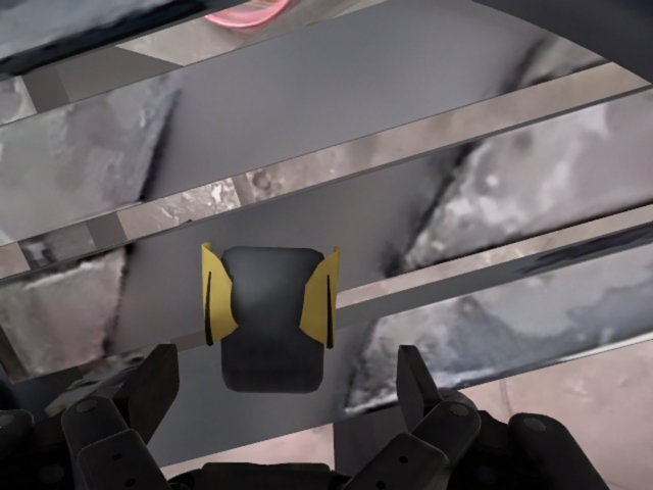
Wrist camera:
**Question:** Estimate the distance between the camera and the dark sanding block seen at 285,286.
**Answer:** Around 176 mm.

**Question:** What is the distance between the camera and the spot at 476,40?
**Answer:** Around 167 mm.

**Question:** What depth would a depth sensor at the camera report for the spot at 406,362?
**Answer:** Around 136 mm.

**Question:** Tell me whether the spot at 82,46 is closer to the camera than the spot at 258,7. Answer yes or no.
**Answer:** Yes.

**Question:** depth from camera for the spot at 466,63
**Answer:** Around 169 mm.

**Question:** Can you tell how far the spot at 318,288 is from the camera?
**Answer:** Around 171 mm.

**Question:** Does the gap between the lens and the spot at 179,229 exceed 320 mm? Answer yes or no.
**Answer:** No.

